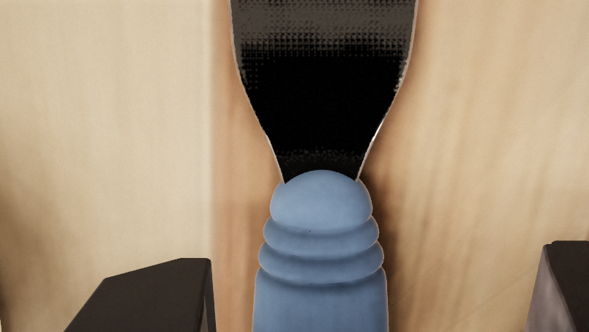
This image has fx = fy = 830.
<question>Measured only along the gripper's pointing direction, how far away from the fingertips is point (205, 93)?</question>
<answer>Along the tool axis, point (205, 93) sits beyond the tool tip by 2.7 centimetres.</answer>
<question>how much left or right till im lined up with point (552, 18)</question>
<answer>The side-to-side move that centers the gripper on point (552, 18) is 2.5 centimetres to the right.</answer>
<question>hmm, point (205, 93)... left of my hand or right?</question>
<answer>In the photo, point (205, 93) is found to the left of the gripper.</answer>
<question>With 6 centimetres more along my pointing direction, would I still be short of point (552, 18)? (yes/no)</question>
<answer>no</answer>
